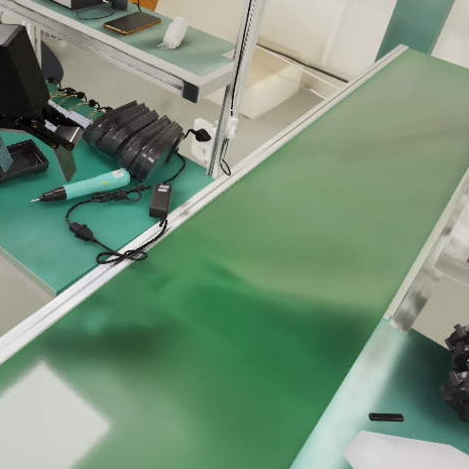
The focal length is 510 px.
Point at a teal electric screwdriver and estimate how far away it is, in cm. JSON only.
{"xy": [56, 193], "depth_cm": 122.6}
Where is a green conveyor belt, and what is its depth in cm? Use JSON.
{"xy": [374, 169], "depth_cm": 156.5}
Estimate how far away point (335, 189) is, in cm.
145.7
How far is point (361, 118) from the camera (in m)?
1.825
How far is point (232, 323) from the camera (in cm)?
103.6
